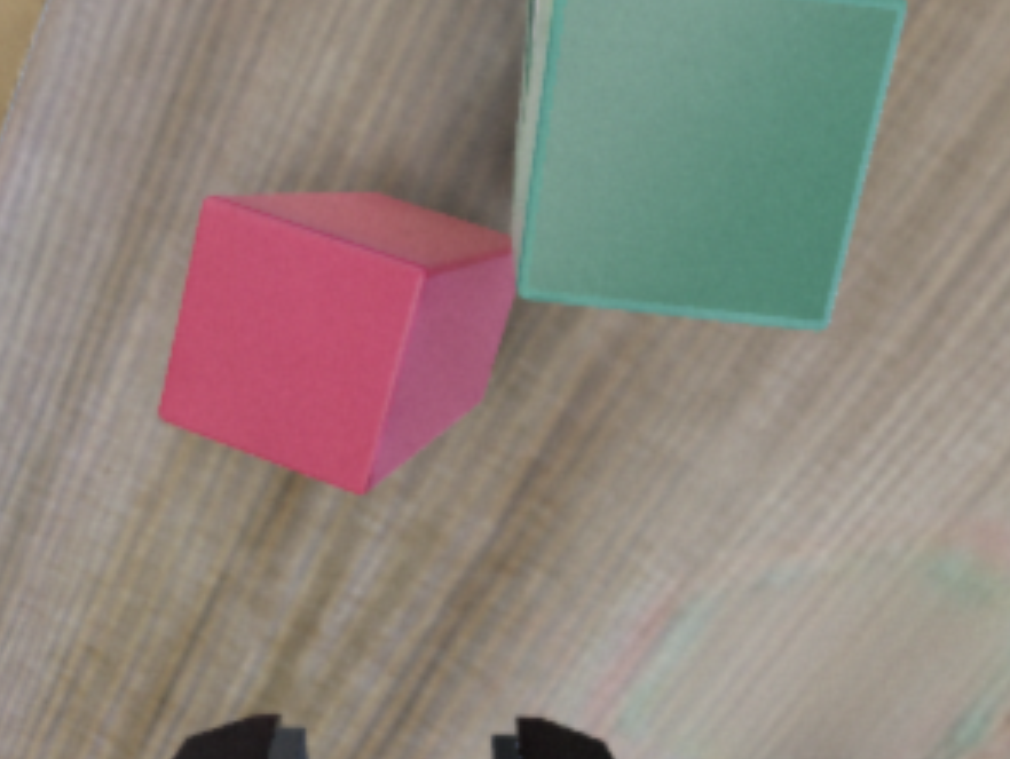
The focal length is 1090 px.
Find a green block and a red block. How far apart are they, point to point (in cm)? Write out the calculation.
Green block: at (733, 176), depth ≈ 9.5 cm
Red block: at (355, 317), depth ≈ 12.6 cm
Gap in the image plane ≈ 3.7 cm
Depth gap = 12.6 - 9.5 = 3.1 cm
Straight-line distance = √(gap in the image plane² + depth gap²) = √(3.7² + 3.1²) = 4.8 cm
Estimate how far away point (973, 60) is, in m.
0.175
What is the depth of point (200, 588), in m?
0.216
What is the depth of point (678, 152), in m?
0.094
